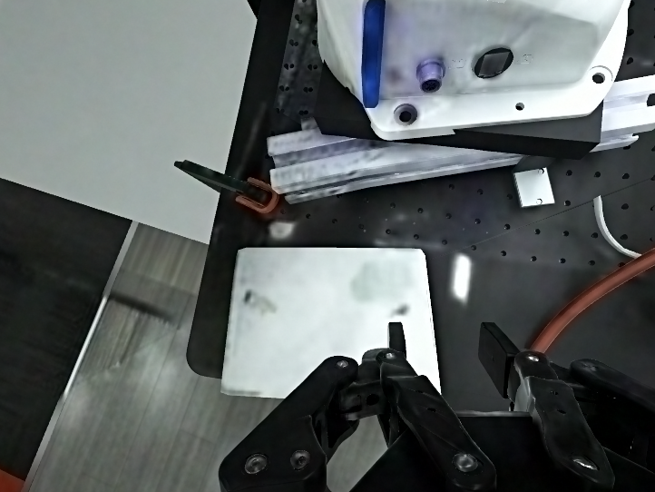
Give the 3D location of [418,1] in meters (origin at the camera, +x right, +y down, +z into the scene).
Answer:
(0.047, -0.120, 0.156)

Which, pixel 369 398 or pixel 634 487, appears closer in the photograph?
pixel 634 487

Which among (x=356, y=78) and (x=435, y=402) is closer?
(x=435, y=402)

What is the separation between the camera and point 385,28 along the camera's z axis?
0.173m

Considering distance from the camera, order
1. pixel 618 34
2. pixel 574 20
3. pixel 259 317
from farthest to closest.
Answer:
1. pixel 259 317
2. pixel 618 34
3. pixel 574 20

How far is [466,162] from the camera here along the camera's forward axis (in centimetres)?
25.8

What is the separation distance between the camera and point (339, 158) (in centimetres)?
25.5

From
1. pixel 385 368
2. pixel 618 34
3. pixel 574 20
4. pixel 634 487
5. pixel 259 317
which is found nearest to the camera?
pixel 634 487

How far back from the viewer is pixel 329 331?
0.280m

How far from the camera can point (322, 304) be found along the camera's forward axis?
0.288m

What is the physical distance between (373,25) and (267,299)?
0.231m

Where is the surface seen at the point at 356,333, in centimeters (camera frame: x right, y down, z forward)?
(3.0, 8.3, 27.3)

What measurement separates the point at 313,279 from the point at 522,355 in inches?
8.25

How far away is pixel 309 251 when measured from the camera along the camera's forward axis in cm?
30.4

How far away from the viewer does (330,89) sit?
0.798 feet

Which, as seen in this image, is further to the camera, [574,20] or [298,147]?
[298,147]

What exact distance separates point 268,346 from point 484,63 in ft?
0.925

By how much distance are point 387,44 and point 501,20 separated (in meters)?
0.061

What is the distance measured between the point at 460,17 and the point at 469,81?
0.158ft

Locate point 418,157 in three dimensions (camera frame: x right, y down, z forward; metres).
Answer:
(0.075, -0.069, 0.238)

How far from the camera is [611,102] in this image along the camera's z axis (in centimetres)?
21.3

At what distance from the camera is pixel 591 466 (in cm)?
5.4

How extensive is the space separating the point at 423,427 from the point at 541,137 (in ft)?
0.701
